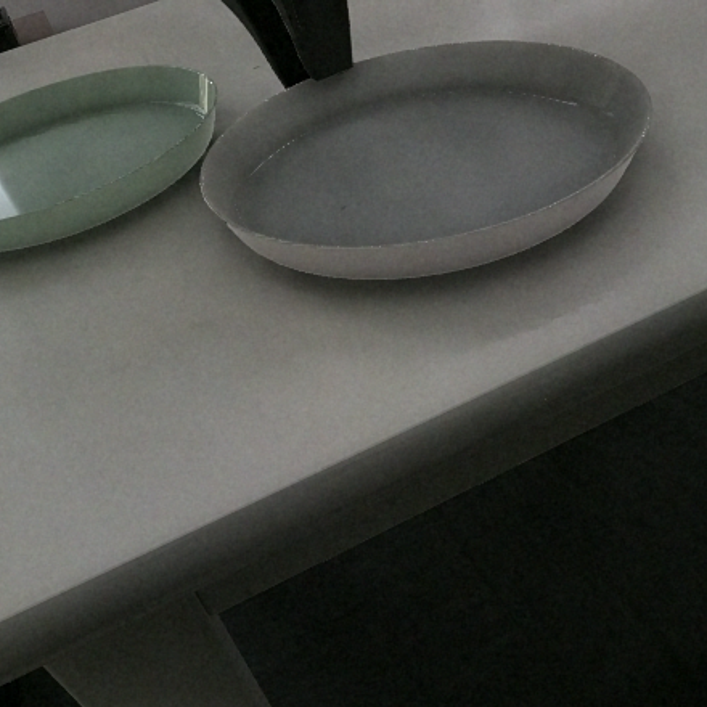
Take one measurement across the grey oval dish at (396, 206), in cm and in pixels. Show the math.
Real size: about 18.2 cm
Opposite edges: (207, 205), (652, 116)
Size in pixels = sqrt((652 - 207)^2 + (205 - 116)^2) = 454 px
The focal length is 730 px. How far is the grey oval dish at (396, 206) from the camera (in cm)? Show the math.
Distance from the camera = focal length * real size / size in pixels = 730 * 18.2 / 454 = 29.3 cm
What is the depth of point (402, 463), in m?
0.22
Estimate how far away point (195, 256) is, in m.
0.31
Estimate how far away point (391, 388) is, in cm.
22.4
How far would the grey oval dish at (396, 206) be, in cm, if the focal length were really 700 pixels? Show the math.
Distance from the camera = focal length * real size / size in pixels = 700 * 18.2 / 454 = 28.1 cm
